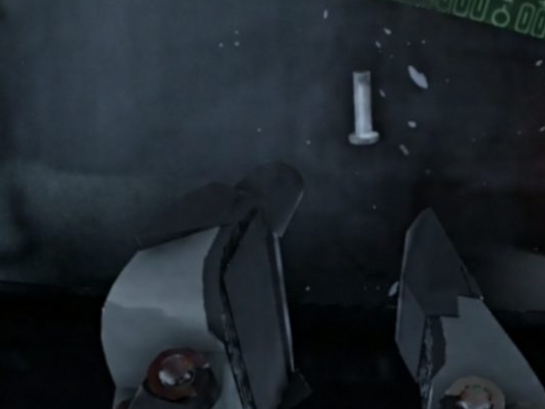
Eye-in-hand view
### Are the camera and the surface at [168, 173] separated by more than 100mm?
Yep

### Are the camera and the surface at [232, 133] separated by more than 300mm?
Nope

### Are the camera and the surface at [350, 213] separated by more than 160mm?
Yep

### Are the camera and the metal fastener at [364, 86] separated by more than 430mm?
Nope

